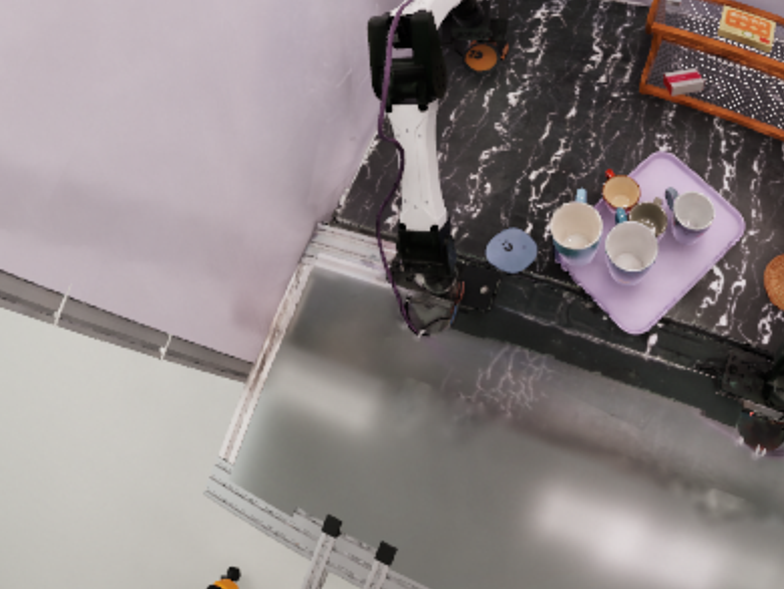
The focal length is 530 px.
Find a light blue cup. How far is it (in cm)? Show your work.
Location: (577, 224)
Endpoints: (563, 205), (592, 259)
Span in pixels = sqrt((592 - 563)^2 + (259 - 205)^2) = 61 px
Real span ≈ 9.8 cm
Distance from the camera = focal length * real span / span in pixels = 530 * 9.8 / 61 = 85.1 cm
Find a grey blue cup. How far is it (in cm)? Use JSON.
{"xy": [698, 206], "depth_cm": 78.3}
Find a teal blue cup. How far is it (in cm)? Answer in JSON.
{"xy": [638, 244], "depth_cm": 81.3}
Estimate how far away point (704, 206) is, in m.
0.769
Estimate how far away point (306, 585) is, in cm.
89.1
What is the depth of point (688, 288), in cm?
80.0
